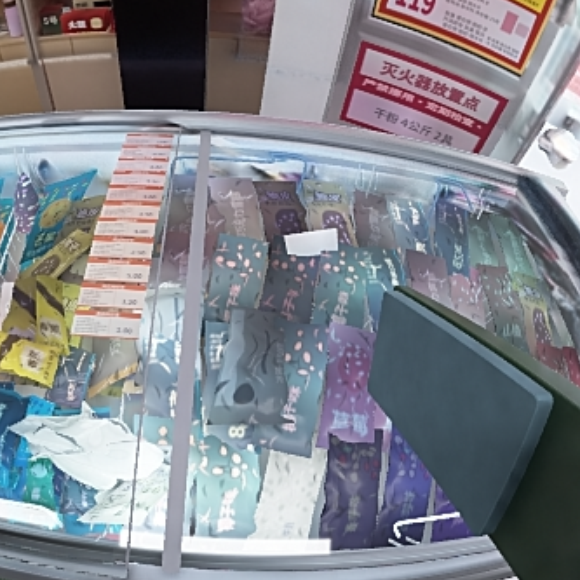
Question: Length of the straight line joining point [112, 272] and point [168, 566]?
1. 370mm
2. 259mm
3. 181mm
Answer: 1. 370mm

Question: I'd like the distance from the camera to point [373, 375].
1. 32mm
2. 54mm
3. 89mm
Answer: 3. 89mm

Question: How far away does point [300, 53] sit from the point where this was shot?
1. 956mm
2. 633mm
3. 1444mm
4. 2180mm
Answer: 3. 1444mm

